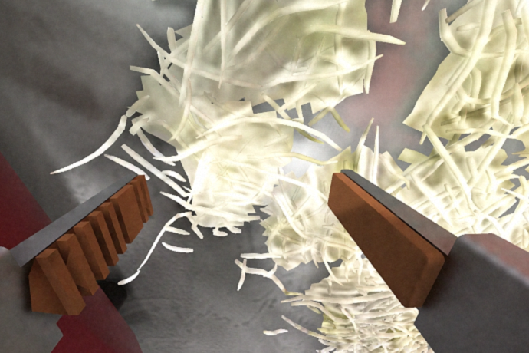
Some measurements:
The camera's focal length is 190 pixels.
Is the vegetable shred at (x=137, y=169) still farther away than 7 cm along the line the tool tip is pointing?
No.

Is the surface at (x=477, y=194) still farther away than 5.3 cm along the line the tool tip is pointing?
No.

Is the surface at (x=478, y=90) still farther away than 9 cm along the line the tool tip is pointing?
No.

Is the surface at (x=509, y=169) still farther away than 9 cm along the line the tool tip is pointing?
No.

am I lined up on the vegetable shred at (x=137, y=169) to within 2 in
No.

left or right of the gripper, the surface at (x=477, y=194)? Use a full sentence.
From the hand's current position, the surface at (x=477, y=194) is to the right.

